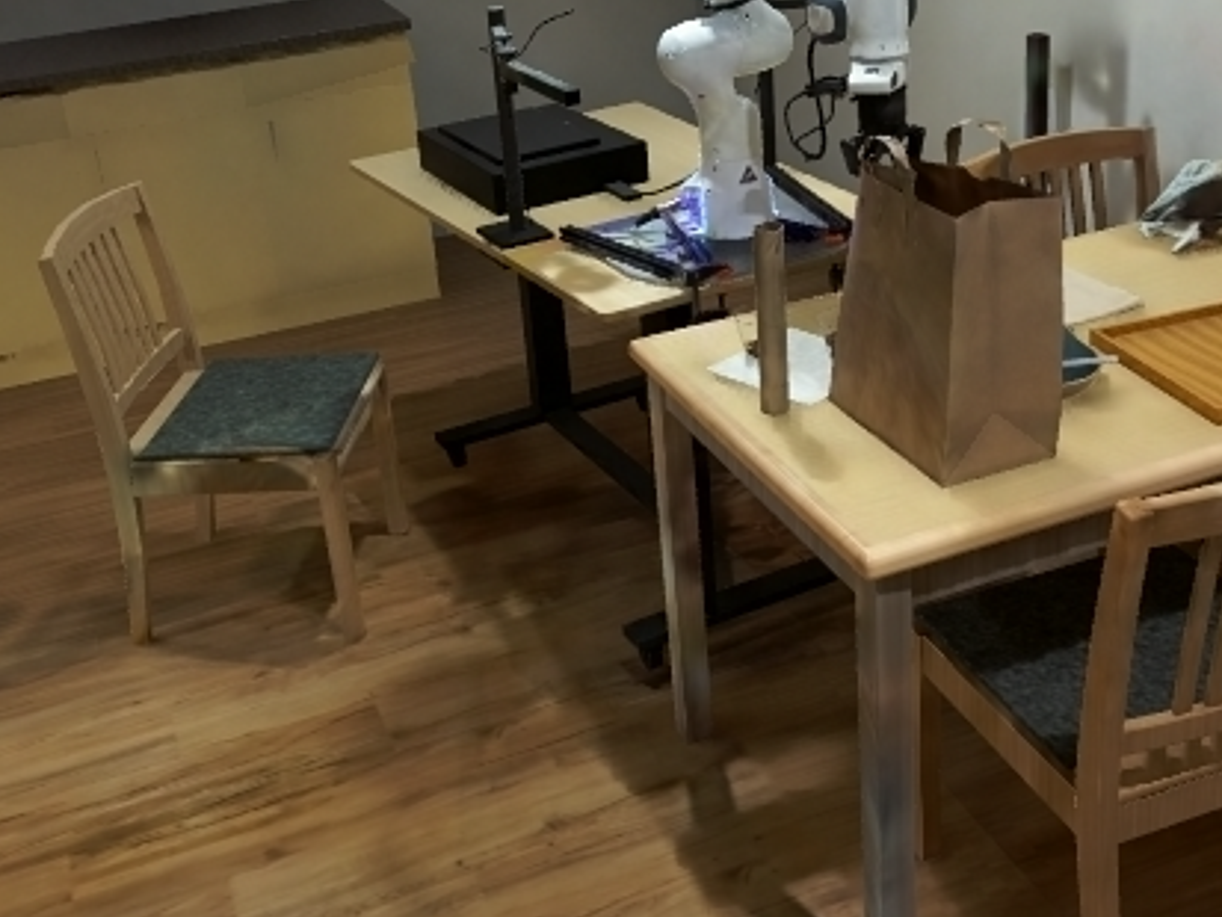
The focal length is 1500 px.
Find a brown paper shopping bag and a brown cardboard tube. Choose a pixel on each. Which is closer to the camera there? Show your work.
Brown paper shopping bag: at (969, 374), depth ≈ 187.7 cm
Brown cardboard tube: at (764, 291), depth ≈ 206.7 cm
Comparison: 187.7 < 206.7
Closer to the camera: brown paper shopping bag
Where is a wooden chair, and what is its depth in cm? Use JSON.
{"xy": [1084, 655], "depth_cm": 208.5}
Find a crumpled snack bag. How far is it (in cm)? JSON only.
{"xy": [1220, 202], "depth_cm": 274.1}
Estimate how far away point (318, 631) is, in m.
3.104
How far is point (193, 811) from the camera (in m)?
2.617
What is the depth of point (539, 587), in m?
3.187
